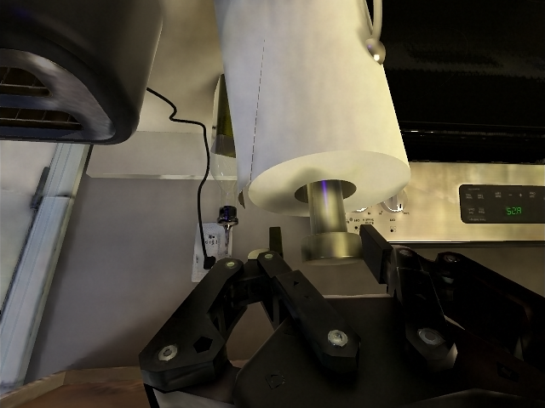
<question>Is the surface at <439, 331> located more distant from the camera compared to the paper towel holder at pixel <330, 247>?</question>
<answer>no</answer>
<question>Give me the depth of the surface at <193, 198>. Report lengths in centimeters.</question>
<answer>About 54.0 cm from the camera.</answer>
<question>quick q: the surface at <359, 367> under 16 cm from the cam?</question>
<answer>yes</answer>
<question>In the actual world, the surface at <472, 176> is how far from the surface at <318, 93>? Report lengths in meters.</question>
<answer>Approximately 0.504 m.</answer>
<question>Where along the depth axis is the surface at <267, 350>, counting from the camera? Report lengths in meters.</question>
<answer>Roughly 0.072 m from the viewpoint.</answer>
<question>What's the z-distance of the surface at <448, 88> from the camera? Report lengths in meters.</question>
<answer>The camera is 0.456 m from the surface at <448, 88>.</answer>
